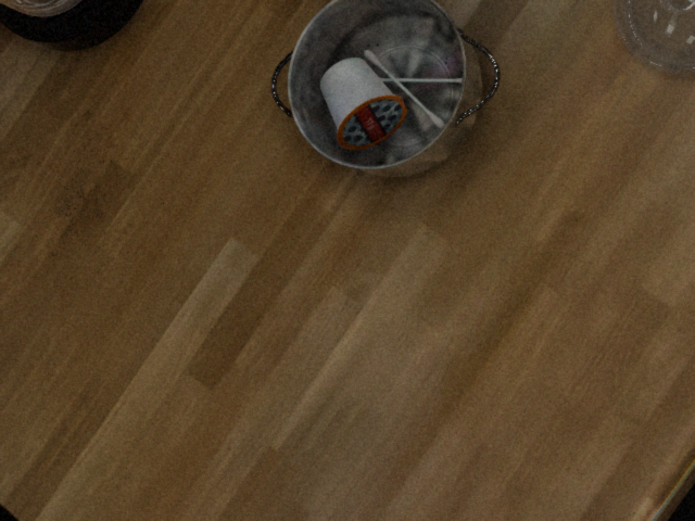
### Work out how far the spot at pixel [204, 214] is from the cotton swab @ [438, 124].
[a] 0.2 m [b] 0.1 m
[a]

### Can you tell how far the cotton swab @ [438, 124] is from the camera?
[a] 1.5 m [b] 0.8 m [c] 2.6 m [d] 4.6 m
[a]

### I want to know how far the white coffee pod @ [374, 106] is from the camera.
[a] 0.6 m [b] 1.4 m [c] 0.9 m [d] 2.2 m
[b]

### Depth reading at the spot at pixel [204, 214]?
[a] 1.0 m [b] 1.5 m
[b]

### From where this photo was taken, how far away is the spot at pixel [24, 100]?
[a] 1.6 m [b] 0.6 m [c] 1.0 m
[a]

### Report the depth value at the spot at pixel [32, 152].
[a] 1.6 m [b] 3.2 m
[a]

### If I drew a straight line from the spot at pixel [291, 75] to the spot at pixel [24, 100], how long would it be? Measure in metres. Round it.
0.2 m

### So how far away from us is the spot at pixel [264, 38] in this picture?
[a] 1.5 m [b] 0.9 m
[a]

